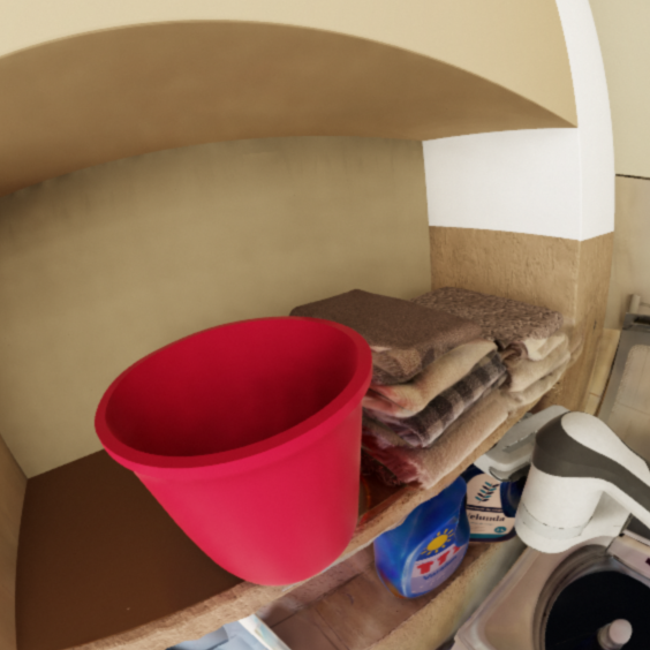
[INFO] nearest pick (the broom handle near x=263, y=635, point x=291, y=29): point x=291, y=29
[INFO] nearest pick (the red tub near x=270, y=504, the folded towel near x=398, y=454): the red tub
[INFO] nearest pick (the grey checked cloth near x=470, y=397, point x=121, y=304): the grey checked cloth near x=470, y=397
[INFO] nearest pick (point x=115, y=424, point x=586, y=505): point x=115, y=424
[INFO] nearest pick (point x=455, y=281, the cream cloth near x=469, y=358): the cream cloth near x=469, y=358
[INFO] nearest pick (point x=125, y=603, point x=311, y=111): point x=125, y=603
